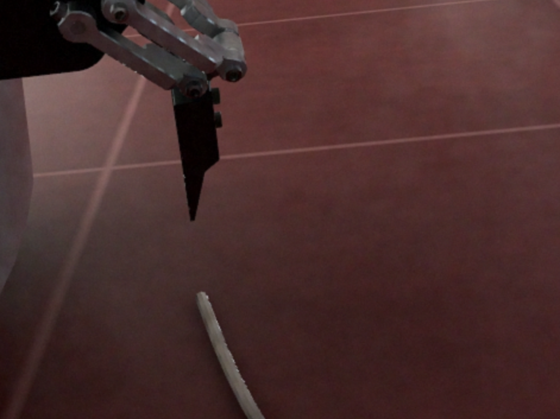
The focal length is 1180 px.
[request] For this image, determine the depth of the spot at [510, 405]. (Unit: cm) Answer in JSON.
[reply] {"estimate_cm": 52.0}
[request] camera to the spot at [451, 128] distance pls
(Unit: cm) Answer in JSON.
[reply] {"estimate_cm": 86.3}
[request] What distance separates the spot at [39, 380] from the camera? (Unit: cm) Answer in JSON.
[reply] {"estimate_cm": 58.2}
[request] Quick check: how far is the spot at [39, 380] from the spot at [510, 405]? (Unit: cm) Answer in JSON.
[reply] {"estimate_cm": 22.9}
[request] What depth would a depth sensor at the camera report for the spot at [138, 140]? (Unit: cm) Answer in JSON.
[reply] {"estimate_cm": 91.2}
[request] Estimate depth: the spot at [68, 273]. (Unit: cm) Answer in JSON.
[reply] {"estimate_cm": 69.6}
